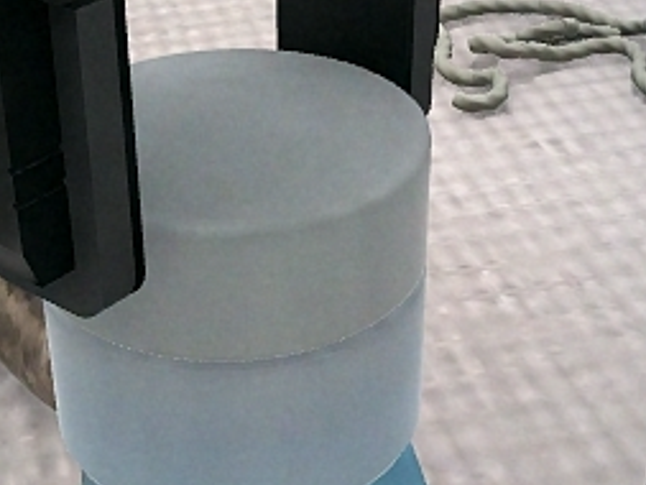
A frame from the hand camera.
Farther one, point x=39, y=213 or the pale round jar located at x=292, y=465?
the pale round jar located at x=292, y=465
What's the camera's distance to point x=287, y=422?
approx. 0.174 meters
Going by depth from the camera, is point x=8, y=236 the nearer one relative to point x=409, y=315? (Y/N)
Y
Tell me the distance between point x=287, y=422 and the pale round jar located at x=292, y=465.
approx. 0.007 meters
Measure the straight-line distance from point x=409, y=315 to point x=39, y=213.
approx. 0.052 meters
how far point x=8, y=236 from point x=356, y=412
approx. 0.051 meters
